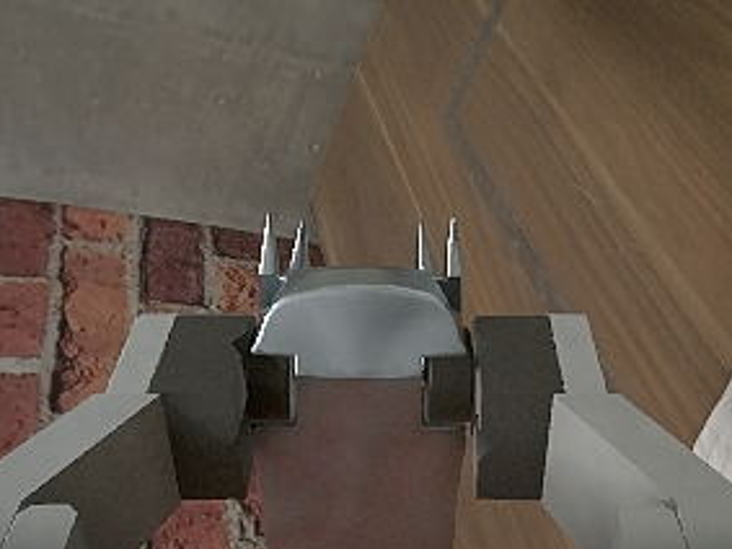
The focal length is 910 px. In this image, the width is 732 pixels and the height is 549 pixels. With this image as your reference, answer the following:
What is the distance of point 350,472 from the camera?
0.124m

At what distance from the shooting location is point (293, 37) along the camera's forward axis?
921mm

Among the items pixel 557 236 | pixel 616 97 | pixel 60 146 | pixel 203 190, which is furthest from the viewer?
pixel 203 190

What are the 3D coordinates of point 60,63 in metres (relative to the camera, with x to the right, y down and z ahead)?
(-0.298, -0.207, 0.893)

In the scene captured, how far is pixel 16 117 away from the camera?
92.4cm

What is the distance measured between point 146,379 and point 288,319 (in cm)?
1.8

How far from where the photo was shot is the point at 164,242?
900 millimetres

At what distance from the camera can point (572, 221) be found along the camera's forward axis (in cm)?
56.9

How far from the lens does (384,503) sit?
0.127 m

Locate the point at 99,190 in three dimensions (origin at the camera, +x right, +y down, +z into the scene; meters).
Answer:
(-0.290, -0.092, 1.001)

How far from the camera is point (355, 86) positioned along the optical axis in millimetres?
948

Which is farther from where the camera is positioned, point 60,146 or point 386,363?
point 60,146

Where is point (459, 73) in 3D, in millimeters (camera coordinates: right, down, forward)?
(76, -164, 733)

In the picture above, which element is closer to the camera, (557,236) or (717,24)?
(717,24)

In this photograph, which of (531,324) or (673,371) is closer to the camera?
(531,324)

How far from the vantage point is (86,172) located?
0.983m

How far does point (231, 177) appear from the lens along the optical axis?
3.357ft

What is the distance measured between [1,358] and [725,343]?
55.4 cm

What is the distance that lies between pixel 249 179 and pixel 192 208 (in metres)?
0.074

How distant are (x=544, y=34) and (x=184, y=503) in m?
0.435

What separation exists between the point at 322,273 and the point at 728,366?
374 millimetres

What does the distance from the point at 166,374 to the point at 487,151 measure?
1.938 feet

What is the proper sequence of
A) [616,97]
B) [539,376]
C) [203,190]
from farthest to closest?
[203,190] → [616,97] → [539,376]
